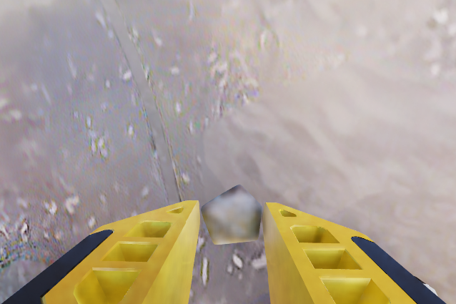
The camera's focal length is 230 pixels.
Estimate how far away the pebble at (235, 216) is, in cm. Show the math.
Physical span ≈ 2.5 cm
Edges: (207, 228), (261, 206)
Span in the image = sqrt((261 - 207)^2 + (228 - 206)^2) = 58 px
Distance = focal length * physical span / span in the image = 230 * 2.5 / 58 = 9.9 cm
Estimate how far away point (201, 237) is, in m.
0.19
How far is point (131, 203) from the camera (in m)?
0.20
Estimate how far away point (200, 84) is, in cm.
19.2
